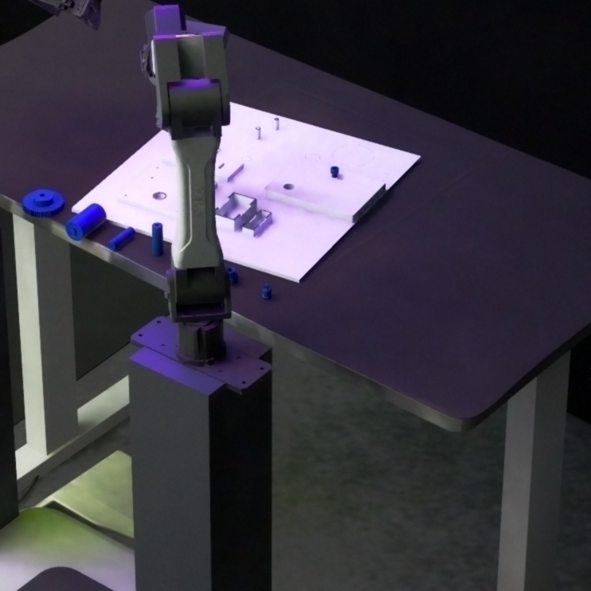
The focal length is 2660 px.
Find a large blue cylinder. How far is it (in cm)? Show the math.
Position in the image: (78, 232)
Endpoints: (68, 235), (103, 208)
Span in the image = sqrt((103 - 68)^2 + (235 - 208)^2) = 44 px
Real span: about 6.6 cm
Distance = focal length * real span / span in the image = 2660 * 6.6 / 44 = 399.0 cm
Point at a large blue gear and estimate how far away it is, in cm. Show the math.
Position in the image: (47, 206)
Endpoints: (22, 203), (64, 203)
Span in the image = 64 - 22 = 42 px
Real span: about 6.3 cm
Distance = focal length * real span / span in the image = 2660 * 6.3 / 42 = 399.0 cm
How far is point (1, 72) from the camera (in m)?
4.29
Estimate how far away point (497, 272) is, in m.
3.77
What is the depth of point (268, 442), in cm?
370.9
